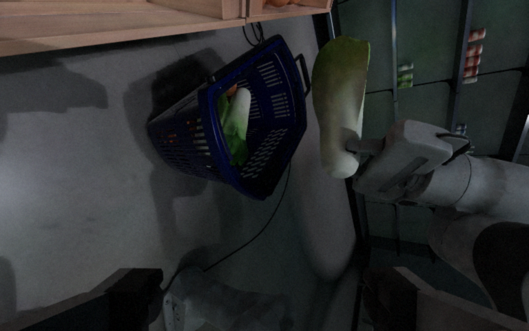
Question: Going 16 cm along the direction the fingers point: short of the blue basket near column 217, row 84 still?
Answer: Yes.

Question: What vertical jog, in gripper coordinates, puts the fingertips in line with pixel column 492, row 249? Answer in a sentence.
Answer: The gripper's vertical error to pixel column 492, row 249, expressed in its own frame, is 5.4 cm down.

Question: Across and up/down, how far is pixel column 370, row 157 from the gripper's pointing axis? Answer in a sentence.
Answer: The sideways and vertical offset from the gripper's axis to pixel column 370, row 157 is 18.8 cm to the right and 5.1 cm up.

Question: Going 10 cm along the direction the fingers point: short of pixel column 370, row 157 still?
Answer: Yes.

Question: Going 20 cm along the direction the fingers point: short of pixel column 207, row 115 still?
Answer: Yes.

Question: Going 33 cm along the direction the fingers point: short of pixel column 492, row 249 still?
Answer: No.

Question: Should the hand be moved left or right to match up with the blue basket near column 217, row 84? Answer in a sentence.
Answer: Relative to the gripper, the blue basket near column 217, row 84 is on the left.

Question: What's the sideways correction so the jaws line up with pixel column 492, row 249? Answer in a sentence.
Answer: Relative to the jaws, the side-to-side position of pixel column 492, row 249 is 26.1 cm to the right.

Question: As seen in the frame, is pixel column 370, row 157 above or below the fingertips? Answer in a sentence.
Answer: In the frame, pixel column 370, row 157 is above the fingertips.

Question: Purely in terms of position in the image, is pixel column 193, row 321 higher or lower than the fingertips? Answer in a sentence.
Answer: Pixel column 193, row 321 is lower in the image.

